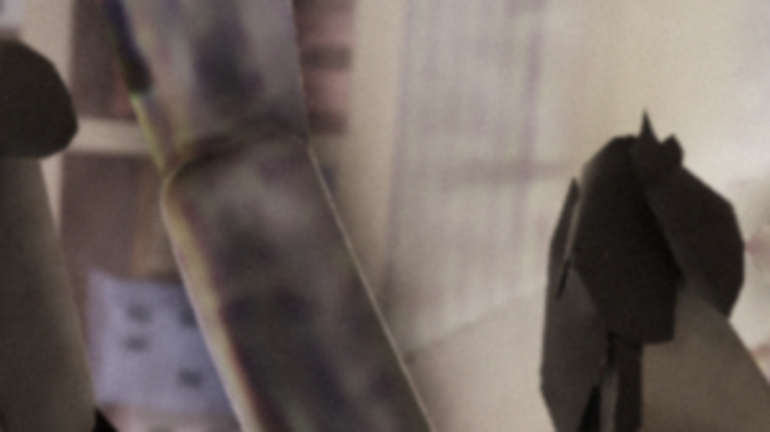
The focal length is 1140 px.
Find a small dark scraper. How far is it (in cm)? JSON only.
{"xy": [257, 322], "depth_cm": 16.5}
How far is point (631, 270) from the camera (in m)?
0.110
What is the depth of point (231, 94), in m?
0.170
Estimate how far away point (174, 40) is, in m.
0.171
